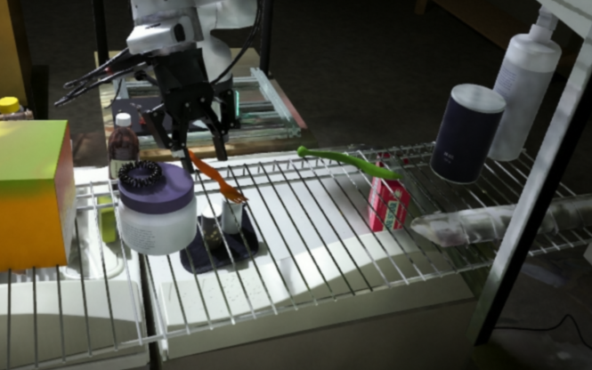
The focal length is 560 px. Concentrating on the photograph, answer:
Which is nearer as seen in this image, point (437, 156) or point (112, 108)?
point (437, 156)

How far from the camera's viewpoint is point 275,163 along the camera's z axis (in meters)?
0.90

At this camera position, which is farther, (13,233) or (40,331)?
(40,331)

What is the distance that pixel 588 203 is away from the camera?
0.85m

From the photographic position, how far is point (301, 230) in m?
1.25

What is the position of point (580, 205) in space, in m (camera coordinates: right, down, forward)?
(0.431, 0.030, 0.846)

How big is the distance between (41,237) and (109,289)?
0.30 meters

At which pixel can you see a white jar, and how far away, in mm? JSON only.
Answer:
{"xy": [160, 234], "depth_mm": 677}

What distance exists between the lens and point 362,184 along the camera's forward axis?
4.638 feet

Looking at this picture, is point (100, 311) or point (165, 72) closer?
point (165, 72)

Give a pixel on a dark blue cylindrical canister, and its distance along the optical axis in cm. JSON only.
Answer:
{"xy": [475, 102], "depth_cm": 83.9}

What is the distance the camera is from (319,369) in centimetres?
112.5

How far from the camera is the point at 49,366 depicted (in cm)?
90.3

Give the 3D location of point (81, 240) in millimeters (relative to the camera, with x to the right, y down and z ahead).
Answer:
(-429, 111, 1138)

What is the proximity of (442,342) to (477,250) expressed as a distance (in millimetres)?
485

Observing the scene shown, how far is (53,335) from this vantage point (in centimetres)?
86.2

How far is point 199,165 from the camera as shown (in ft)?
2.79

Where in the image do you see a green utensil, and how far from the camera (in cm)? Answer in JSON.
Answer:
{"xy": [353, 161], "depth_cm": 90.4}

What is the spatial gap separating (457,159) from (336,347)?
0.45 m

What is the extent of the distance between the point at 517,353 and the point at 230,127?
5.932 feet
